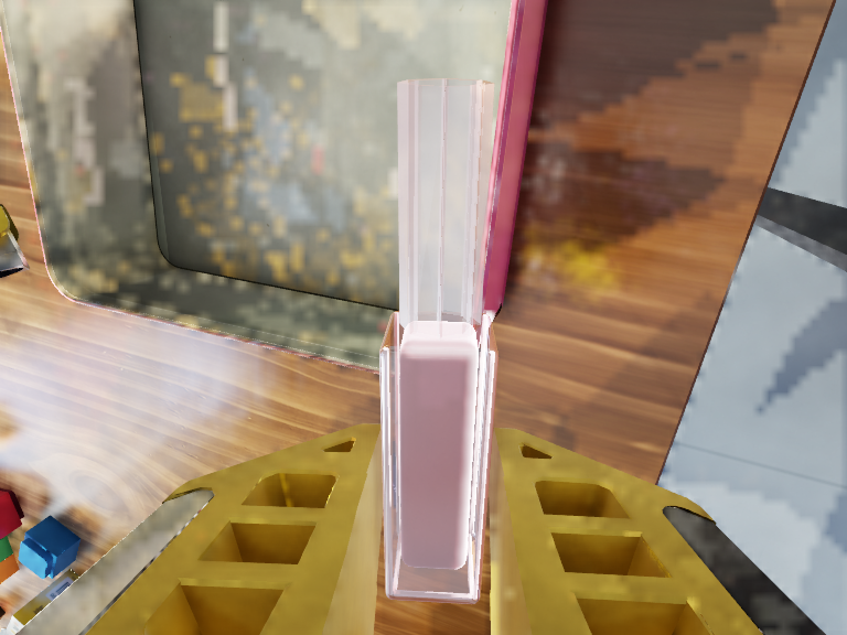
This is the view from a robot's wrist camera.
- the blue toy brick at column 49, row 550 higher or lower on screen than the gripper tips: Lower
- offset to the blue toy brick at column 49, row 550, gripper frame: Left 291 mm, down 268 mm, forward 136 mm
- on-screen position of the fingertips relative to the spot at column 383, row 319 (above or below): Below
